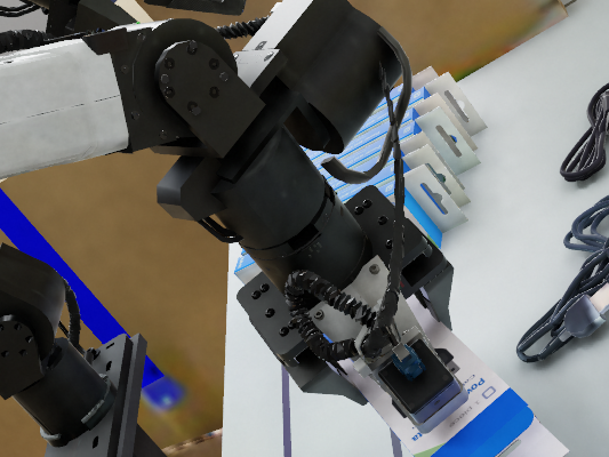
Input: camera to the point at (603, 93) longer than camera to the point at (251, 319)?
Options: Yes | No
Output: Yes
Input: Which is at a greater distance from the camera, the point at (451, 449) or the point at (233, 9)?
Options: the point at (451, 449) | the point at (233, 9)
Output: the point at (233, 9)
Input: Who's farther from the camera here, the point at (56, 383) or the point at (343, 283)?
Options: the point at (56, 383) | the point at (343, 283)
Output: the point at (56, 383)
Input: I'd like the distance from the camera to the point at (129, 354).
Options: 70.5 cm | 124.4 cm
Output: 124.4 cm
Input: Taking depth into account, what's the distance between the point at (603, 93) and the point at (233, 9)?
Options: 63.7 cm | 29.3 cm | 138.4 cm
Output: 29.3 cm
